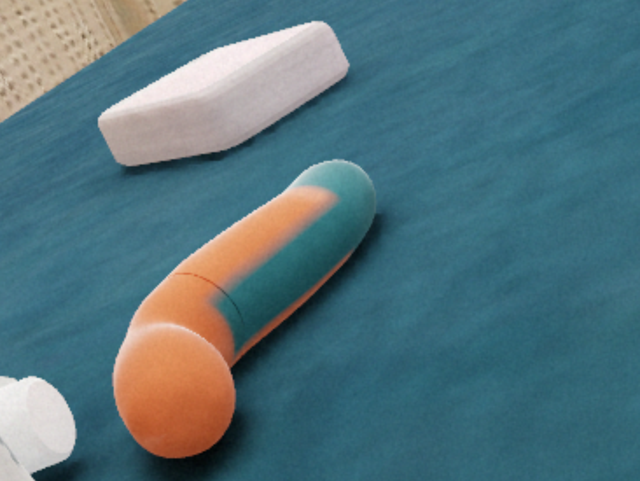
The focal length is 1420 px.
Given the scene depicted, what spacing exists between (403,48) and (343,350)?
0.244 metres

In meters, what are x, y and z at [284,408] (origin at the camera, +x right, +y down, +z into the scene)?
(-0.005, 0.025, 0.214)

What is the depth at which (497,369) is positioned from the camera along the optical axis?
7.51 inches

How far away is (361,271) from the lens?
0.258m

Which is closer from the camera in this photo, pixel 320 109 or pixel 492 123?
pixel 492 123

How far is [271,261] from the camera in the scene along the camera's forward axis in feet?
0.811

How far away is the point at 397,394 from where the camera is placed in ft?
0.652

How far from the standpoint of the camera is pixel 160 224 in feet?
1.227

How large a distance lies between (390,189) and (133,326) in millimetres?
87

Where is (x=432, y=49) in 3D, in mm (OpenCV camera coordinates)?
(34, -58, 428)

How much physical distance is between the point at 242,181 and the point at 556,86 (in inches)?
3.81

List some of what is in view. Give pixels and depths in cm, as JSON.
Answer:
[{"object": "orange bent stick", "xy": [296, 249], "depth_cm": 25.2}]

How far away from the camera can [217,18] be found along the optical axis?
81.9 cm

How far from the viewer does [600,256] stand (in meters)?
0.212

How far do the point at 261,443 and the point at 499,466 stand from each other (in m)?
0.050

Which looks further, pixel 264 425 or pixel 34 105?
pixel 34 105

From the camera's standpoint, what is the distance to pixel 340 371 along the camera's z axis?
21.7 centimetres
